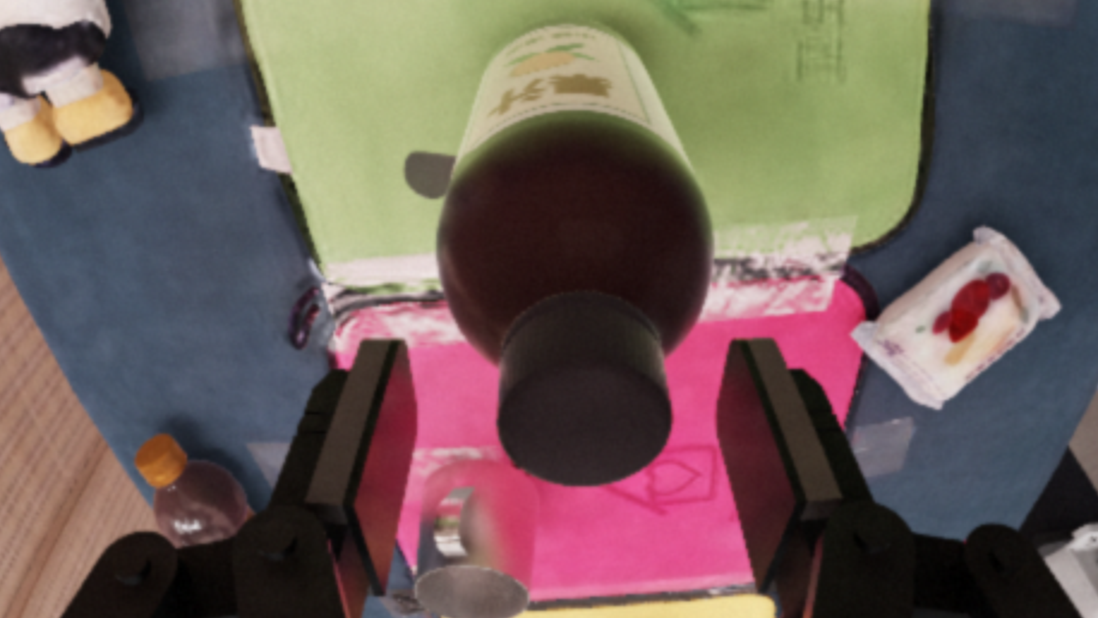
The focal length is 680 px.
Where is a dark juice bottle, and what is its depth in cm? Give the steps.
Position in the image: (595, 120)
Opposite edges: (436, 245), (687, 161)
Size in pixels = sqrt((687 - 436)^2 + (245 - 161)^2) = 265 px
True size ≈ 5.8 cm
Distance from the camera = focal length * true size / size in pixels = 680 * 5.8 / 265 = 14.9 cm
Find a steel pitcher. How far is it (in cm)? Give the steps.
Position in the image: (471, 497)
Opposite edges: (417, 558), (531, 569)
Size in pixels = sqrt((531 - 417)^2 + (569 - 558)^2) = 115 px
True size ≈ 6.3 cm
Distance from the camera = focal length * true size / size in pixels = 680 * 6.3 / 115 = 37.3 cm
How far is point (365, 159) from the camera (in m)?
0.286
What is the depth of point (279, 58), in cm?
25.8
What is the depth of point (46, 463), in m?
0.846
